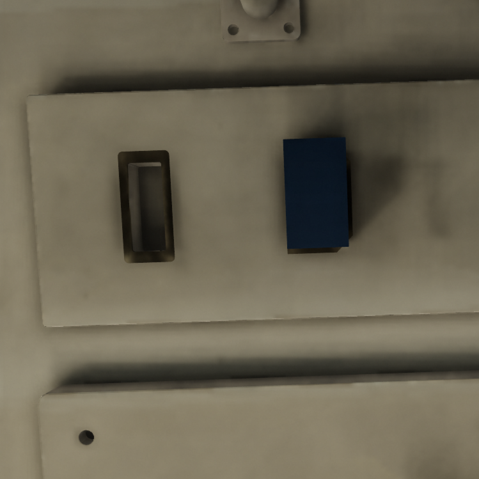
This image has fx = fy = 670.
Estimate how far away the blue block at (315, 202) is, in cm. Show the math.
True span ≈ 2.1 cm
Edges: (314, 138), (317, 248)
Apparent span = √((317 - 314)² + (248 - 138)²) = 110 px
Distance from the camera = focal length · true span / apparent span = 670 · 2.1 / 110 = 12.8 cm
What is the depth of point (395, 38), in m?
0.151
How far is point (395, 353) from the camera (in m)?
0.158
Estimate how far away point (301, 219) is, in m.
0.130
